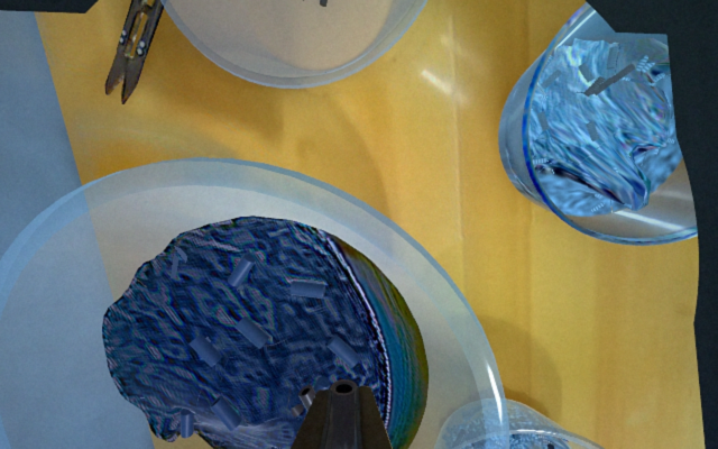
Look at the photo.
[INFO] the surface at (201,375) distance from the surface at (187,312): 1.6 inches
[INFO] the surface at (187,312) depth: 7.4 inches
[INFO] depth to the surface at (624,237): 6.0 inches
